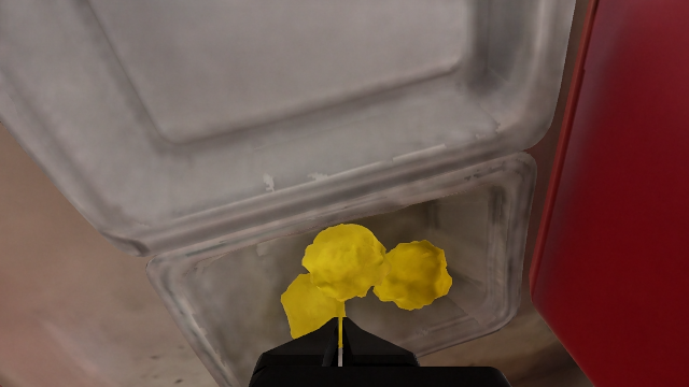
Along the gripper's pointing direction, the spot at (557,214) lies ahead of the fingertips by 2 centimetres.
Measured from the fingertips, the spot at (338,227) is 5 centimetres away.
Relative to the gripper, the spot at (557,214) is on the right.
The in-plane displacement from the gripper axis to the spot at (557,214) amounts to 12 centimetres right and 5 centimetres up.
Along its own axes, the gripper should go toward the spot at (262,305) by 4 centimetres left and 1 centimetre up.
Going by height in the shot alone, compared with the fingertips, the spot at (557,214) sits higher.
